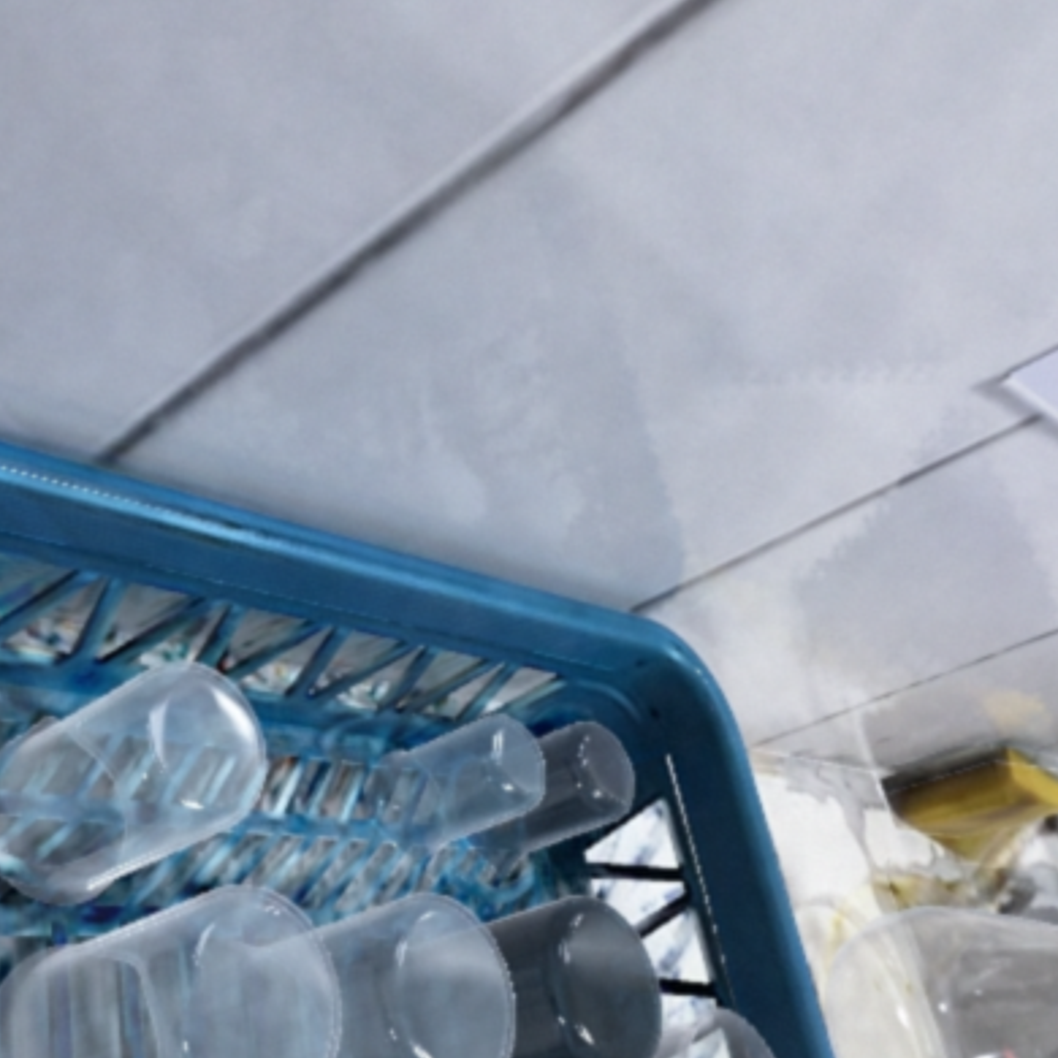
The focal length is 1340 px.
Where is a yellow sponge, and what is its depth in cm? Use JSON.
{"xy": [926, 798], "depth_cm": 68.0}
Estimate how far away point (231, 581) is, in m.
0.331
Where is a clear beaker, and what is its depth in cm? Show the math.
Pixel: (77, 774)
Opposite edges: (84, 708), (160, 857)
Apparent span = √((160 − 84)² + (857 − 708)²) = 167 px
True span ≈ 3.7 cm
Distance from the camera = focal length × true span / apparent span = 1340 × 3.7 / 167 = 29.7 cm
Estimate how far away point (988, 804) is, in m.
0.661
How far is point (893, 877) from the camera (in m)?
0.657
